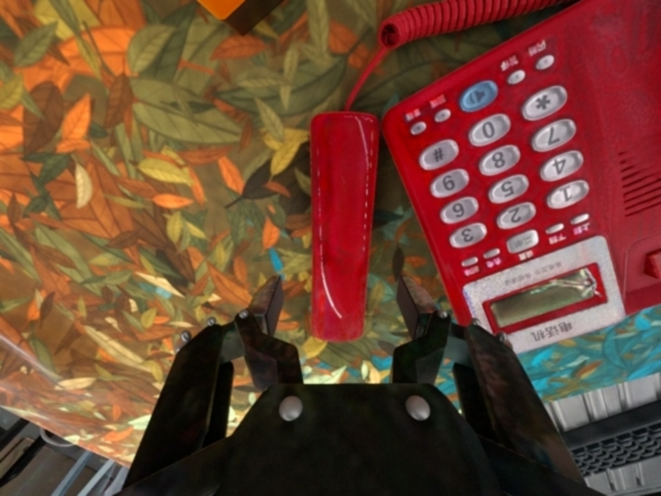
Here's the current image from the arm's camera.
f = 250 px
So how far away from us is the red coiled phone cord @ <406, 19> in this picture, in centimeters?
The red coiled phone cord @ <406, 19> sits about 13.5 cm away.

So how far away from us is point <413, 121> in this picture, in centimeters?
Point <413, 121> sits about 14.8 cm away.

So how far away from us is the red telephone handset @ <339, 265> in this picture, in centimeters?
The red telephone handset @ <339, 265> sits about 17.9 cm away.

